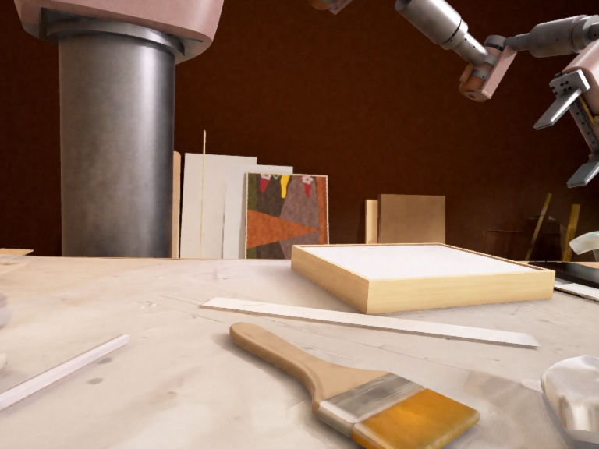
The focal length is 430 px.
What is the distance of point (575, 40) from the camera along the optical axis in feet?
2.363

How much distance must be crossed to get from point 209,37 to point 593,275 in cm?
59.0

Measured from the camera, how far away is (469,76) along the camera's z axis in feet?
2.995

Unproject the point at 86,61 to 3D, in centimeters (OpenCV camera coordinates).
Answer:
(-27.8, -21.2, 56.4)

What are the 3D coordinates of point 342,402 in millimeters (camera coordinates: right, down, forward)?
(20, 82, 198)

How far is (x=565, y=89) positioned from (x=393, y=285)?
0.378 m

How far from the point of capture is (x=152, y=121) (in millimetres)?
605

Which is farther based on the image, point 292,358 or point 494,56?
point 494,56

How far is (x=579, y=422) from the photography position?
0.186 m

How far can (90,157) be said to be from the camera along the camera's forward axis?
1.896ft

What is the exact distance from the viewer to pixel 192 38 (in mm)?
614

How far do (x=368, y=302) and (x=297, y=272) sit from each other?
15.4 cm

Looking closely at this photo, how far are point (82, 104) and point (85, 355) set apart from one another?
0.436 m

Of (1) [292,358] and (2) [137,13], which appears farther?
(2) [137,13]

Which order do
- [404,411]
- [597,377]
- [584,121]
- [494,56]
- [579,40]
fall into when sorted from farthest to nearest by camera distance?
[494,56] > [579,40] > [584,121] > [597,377] > [404,411]

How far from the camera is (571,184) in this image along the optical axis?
0.532 m

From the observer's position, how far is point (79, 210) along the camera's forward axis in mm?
589
